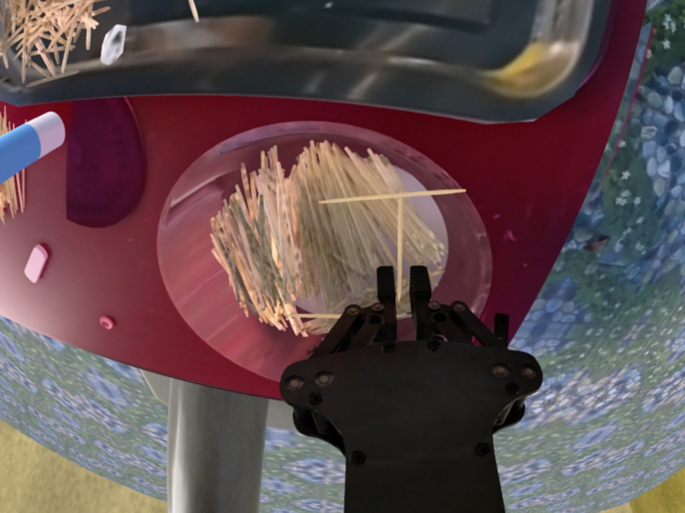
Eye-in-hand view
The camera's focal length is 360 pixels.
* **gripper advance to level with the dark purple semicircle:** 0.4 in
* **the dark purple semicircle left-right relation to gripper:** left
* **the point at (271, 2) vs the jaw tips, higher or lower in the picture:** higher
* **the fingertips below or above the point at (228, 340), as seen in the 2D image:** above
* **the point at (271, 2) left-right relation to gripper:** left
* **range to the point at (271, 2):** 4.4 in
